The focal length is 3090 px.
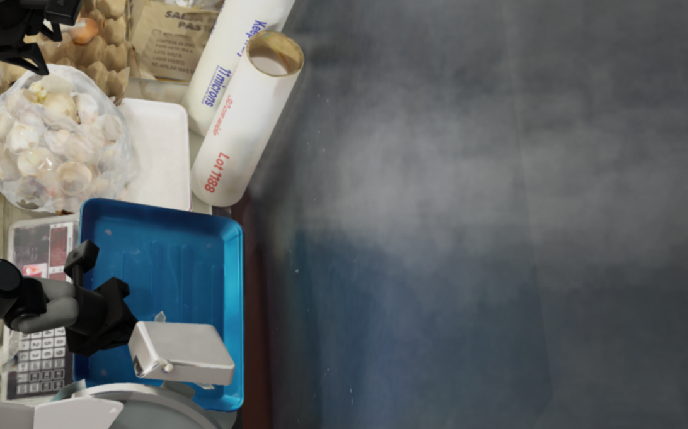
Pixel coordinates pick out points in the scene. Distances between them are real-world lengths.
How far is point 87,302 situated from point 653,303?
4.026ft

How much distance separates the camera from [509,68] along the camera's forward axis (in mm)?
3446

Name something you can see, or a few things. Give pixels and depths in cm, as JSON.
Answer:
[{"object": "white film roll", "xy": [266, 59], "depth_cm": 434.8}]

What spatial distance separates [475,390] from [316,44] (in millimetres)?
935

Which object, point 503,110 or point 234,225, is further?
point 234,225

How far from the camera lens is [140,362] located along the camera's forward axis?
12.339ft

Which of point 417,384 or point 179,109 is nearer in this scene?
point 417,384

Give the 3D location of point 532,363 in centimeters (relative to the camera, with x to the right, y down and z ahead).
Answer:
(19.9, 15.7, 326.9)

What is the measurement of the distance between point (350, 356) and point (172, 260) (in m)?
0.461

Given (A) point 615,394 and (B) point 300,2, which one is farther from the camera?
(B) point 300,2

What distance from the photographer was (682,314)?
2.886 m

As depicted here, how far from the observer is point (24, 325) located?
156.46 inches

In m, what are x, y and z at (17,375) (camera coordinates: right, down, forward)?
(-0.441, 0.217, 4.178)

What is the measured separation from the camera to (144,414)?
12.375 feet

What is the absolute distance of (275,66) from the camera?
435.4 cm

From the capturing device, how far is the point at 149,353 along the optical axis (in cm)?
376.3

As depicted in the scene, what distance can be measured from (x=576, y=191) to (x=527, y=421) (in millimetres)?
255

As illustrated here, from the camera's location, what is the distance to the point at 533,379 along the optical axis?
128.32 inches
